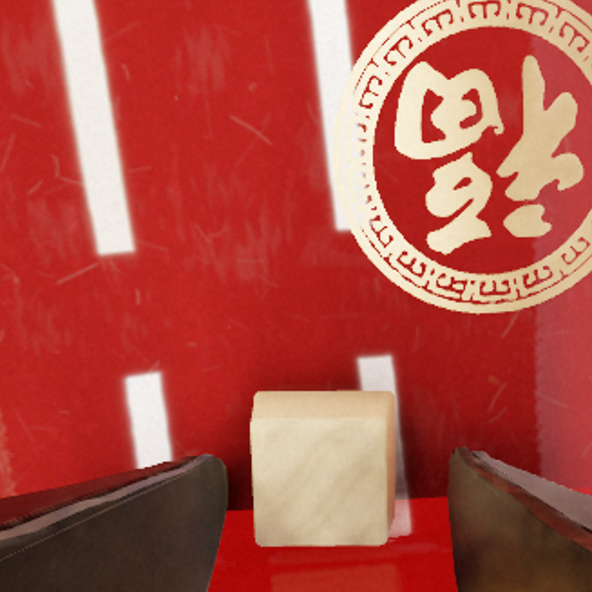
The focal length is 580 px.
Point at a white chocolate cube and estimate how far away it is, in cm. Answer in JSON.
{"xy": [321, 453], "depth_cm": 9.8}
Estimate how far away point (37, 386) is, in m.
0.110
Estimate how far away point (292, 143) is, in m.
0.103
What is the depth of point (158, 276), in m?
0.107
